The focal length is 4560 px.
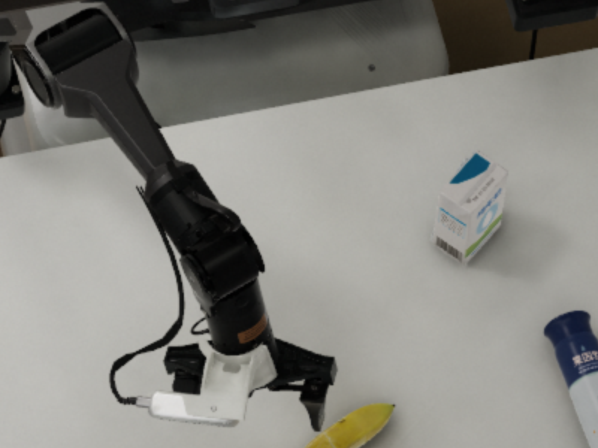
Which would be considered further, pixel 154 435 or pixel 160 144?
pixel 154 435

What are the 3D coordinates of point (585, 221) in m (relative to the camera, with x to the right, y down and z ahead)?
(0.293, -0.002, 4.678)

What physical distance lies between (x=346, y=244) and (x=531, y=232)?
19.1 centimetres

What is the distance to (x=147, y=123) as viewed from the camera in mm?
4237

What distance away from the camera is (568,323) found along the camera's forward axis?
4563mm

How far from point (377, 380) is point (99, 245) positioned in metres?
0.319

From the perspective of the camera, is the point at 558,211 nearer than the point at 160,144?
No

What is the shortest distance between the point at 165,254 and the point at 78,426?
0.711 ft

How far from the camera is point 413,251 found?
4.651m

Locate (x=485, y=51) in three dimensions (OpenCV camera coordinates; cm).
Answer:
(23.1, -21.5, 567.4)

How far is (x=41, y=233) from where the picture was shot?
4642 mm

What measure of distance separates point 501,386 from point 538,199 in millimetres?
224

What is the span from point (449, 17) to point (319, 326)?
116.6 centimetres

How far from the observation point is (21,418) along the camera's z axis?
453.2 centimetres

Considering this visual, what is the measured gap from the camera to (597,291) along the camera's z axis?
463.7 centimetres

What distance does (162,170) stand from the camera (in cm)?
421.2

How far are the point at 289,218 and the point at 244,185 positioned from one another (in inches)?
2.35

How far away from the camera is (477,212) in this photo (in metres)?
4.572

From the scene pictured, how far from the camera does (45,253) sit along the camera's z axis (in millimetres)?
4631

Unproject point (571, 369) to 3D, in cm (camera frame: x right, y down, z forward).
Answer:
(27.1, 14.5, 454.2)
